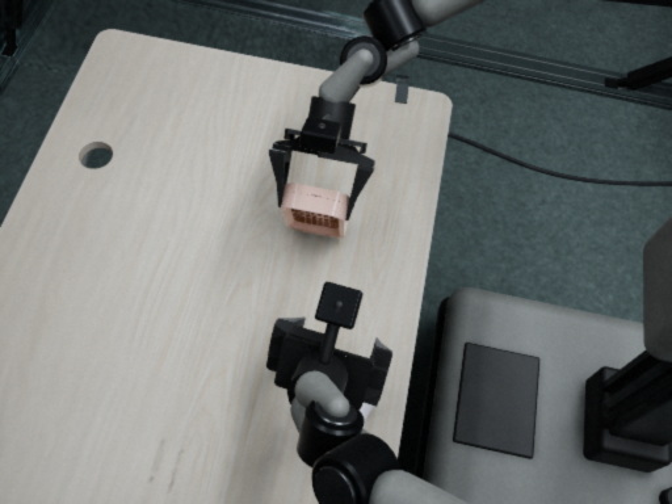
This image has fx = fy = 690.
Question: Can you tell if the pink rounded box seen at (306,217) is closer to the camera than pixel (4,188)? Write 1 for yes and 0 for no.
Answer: 1

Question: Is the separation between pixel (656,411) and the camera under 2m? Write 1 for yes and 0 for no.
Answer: 1

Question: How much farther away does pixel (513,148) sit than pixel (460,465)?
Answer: I'd say 0.60m.

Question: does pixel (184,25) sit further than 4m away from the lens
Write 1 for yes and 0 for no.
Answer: 0

